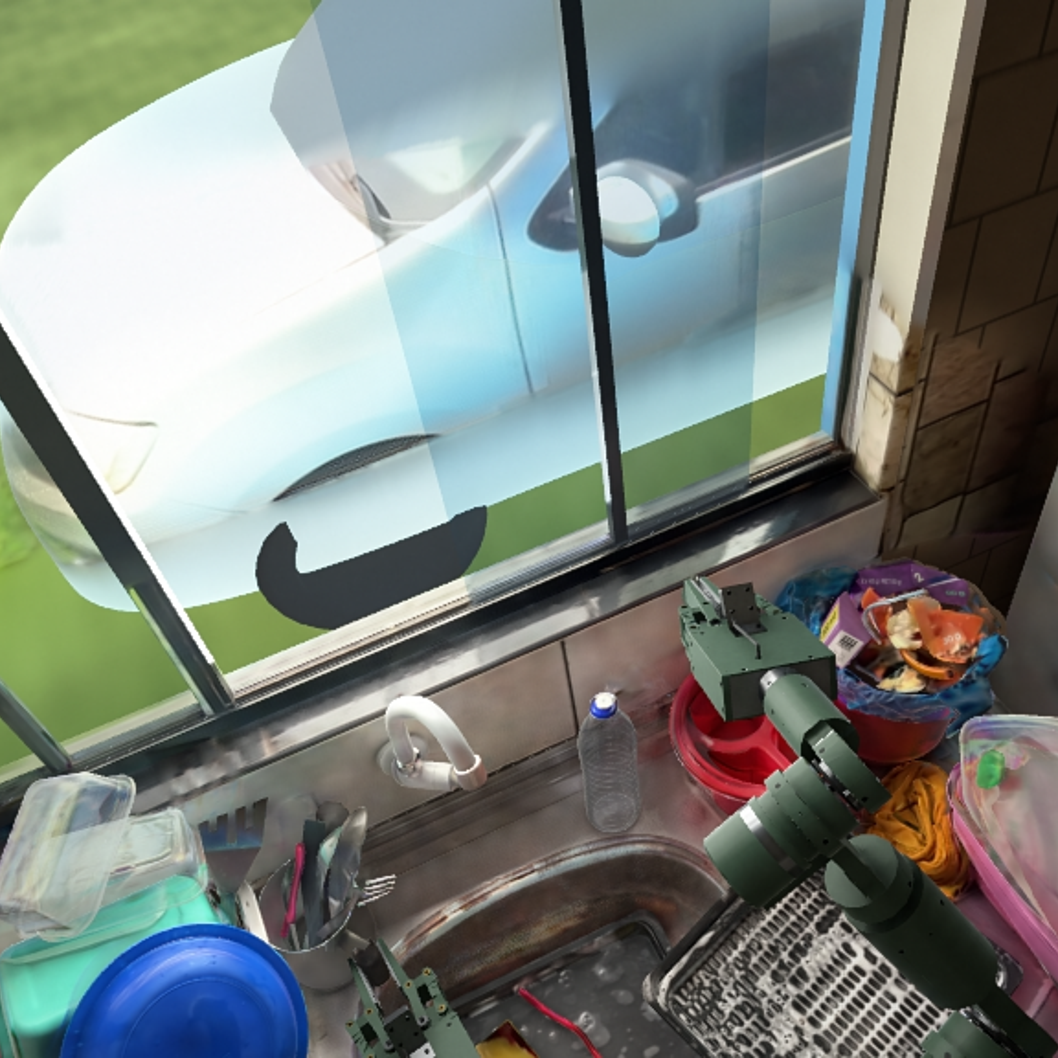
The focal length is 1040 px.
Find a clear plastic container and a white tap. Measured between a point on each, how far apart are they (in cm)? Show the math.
Clear plastic container: pixel (28, 886), depth ~ 89.6 cm
White tap: pixel (469, 772), depth ~ 86.0 cm
Gap across the image ~ 39.8 cm
Depth gap = 89.6 - 86.0 = 3.6 cm
Straight-line distance = sqrt(gap across the image**2 + depth gap**2) = sqrt(39.8**2 + 3.6**2) = 40.0 cm
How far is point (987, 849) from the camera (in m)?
1.005
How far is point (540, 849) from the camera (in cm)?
117.1
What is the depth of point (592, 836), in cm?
117.3
